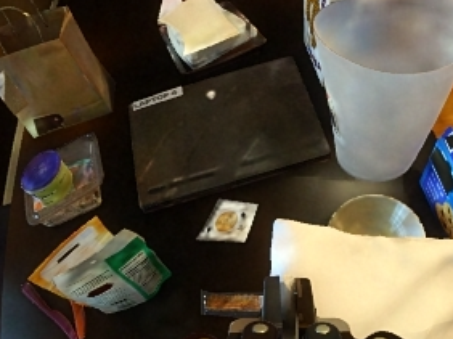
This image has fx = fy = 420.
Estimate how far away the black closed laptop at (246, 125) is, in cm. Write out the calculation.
Real size ≈ 38.9 cm
Endpoints: (133, 158), (313, 106)
Size in pixels = √((313 - 133)² + (158 - 106)²) = 187 px
Distance = focal length × real size / size in pixels = 420 × 38.9 / 187 = 87.4 cm
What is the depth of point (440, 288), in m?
0.238
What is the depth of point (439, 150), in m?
0.662
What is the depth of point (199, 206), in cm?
79.0
